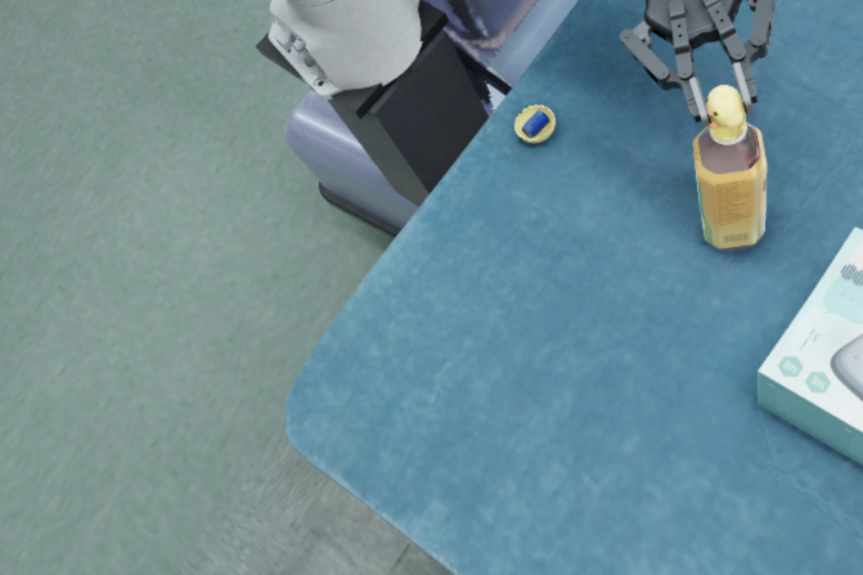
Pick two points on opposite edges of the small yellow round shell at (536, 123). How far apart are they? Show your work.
True size: about 4.7 cm
Edge pixels: (517, 133), (554, 114)
Size in the image = sqrt((554 - 517)^2 + (133 - 114)^2) = 42 px
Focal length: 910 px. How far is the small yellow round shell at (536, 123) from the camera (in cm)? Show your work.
Distance from the camera = focal length * true size / size in the image = 910 * 4.7 / 42 = 101.8 cm
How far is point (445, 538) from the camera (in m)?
0.880
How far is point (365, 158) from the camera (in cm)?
153.5
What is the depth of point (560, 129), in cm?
104.1
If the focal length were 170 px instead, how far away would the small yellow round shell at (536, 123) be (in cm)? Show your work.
Distance from the camera = focal length * true size / size in the image = 170 * 4.7 / 42 = 19.0 cm
